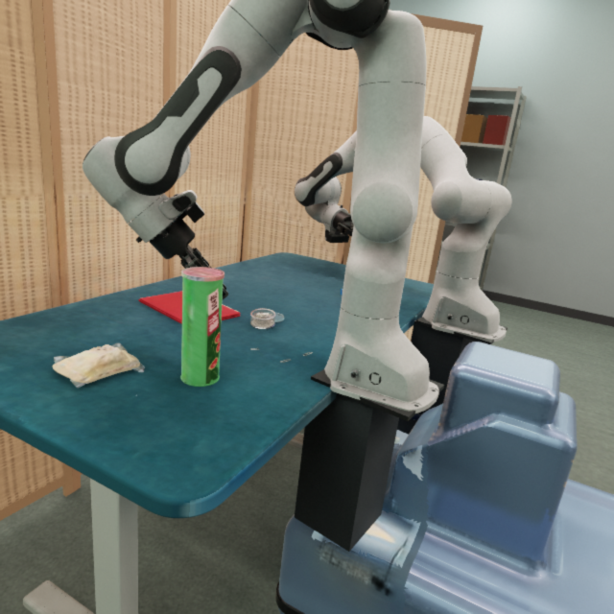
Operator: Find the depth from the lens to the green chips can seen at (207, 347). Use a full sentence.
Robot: The depth of the green chips can seen at (207, 347) is 0.82 metres.
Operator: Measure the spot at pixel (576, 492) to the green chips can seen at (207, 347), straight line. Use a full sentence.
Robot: The distance separating the spot at pixel (576, 492) and the green chips can seen at (207, 347) is roughly 1.05 metres.
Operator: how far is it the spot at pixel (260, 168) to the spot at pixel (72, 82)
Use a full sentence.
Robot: The actual distance between the spot at pixel (260, 168) and the spot at pixel (72, 82) is close to 0.92 metres.
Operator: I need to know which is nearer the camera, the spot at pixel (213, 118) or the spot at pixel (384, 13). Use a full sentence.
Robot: Of the spot at pixel (213, 118) and the spot at pixel (384, 13), the lower depth value goes to the spot at pixel (384, 13).
